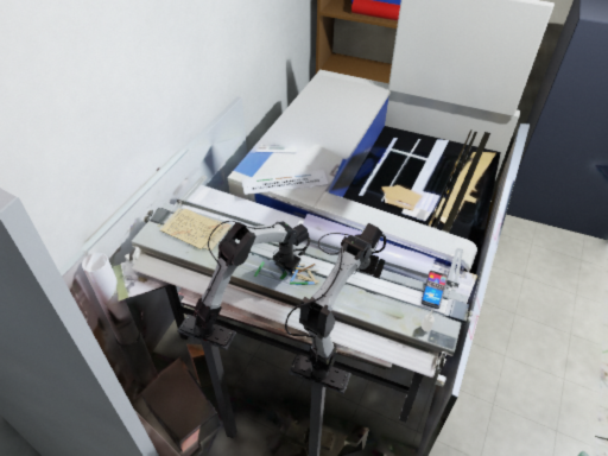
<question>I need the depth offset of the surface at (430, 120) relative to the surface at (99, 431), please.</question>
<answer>Approximately 1.73 m.</answer>
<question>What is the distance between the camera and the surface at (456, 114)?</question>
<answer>Approximately 3.18 m.</answer>
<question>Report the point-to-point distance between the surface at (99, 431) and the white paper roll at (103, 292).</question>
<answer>Approximately 0.76 m.</answer>
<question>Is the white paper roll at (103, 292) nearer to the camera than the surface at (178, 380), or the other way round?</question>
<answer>The white paper roll at (103, 292).</answer>
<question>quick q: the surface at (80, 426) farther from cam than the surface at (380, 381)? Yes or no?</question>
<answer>No.</answer>
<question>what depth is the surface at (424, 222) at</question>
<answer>Approximately 2.79 m.</answer>
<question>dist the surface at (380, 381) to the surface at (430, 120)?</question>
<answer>Approximately 1.71 m.</answer>
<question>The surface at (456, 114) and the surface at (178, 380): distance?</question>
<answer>Approximately 2.29 m.</answer>
